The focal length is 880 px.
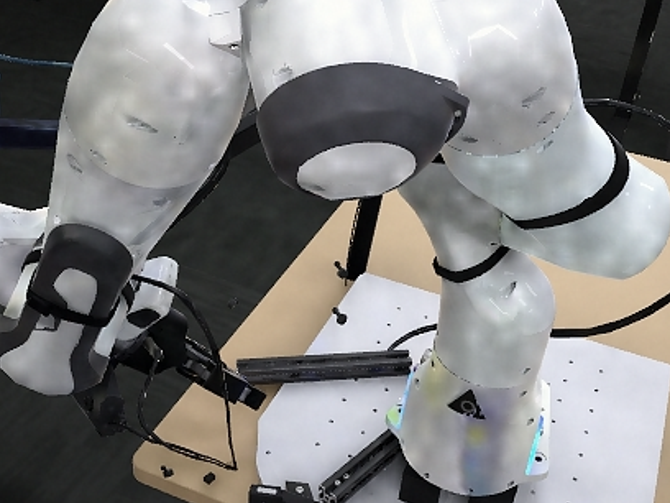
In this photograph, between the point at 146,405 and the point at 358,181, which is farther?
the point at 146,405

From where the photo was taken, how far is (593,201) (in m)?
0.686

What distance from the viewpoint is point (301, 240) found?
2.821 metres

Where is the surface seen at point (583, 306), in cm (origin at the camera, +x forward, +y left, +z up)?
(133.5, -37.8, -8.4)

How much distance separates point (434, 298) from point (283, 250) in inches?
58.95

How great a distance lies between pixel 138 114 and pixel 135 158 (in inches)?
1.57

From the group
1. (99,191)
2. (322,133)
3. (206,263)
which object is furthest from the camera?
(206,263)

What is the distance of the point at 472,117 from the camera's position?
556 millimetres

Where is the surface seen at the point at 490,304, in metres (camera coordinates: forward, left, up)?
(0.810, -0.143, -0.049)

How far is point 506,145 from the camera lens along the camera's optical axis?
0.586m

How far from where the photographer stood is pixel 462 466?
911 mm

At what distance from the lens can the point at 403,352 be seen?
1157 mm

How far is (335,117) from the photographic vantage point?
0.451 m

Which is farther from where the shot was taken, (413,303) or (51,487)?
(51,487)

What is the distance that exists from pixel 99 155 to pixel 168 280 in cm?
32.6

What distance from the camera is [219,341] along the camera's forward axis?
2.387m

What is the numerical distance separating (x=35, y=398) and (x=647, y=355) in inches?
58.96
